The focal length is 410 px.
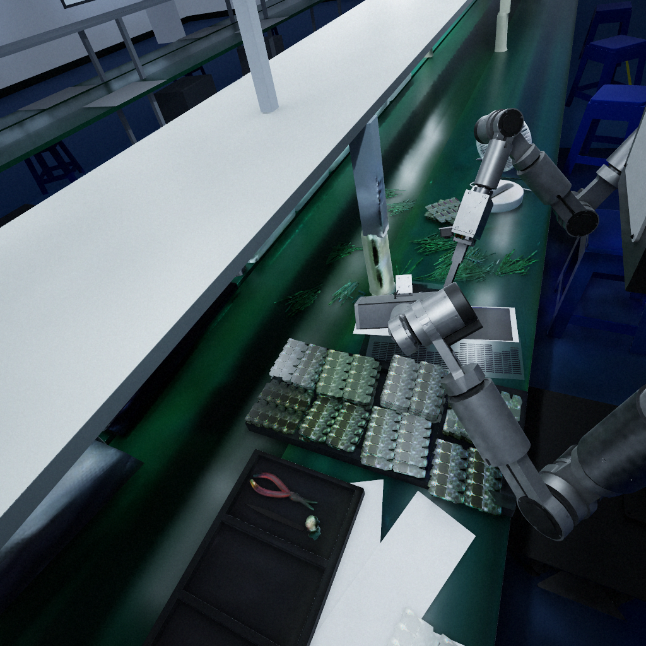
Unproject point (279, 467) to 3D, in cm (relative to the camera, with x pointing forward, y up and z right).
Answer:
(75.7, -27.0, -8.1)

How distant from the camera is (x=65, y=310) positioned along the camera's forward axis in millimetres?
454

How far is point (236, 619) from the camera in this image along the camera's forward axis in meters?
0.599

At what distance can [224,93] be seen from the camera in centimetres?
99.9

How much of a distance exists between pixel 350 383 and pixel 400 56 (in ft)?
2.577

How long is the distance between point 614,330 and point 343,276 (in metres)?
1.229

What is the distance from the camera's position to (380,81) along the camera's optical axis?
0.861m

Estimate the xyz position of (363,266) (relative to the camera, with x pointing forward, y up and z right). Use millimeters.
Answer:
(1171, 163, 117)

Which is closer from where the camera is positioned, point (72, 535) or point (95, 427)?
point (95, 427)

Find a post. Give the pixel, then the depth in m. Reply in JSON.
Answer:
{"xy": [368, 186], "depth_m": 0.846}

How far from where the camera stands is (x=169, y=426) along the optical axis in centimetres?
88.6

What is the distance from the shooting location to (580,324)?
5.545 ft

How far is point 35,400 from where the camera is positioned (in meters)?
0.364

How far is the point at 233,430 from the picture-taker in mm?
852

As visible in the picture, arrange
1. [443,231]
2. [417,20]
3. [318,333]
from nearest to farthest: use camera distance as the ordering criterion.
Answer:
[443,231]
[318,333]
[417,20]

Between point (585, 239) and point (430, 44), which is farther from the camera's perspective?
point (585, 239)

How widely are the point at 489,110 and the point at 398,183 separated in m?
0.696

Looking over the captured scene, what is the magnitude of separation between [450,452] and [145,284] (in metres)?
0.552
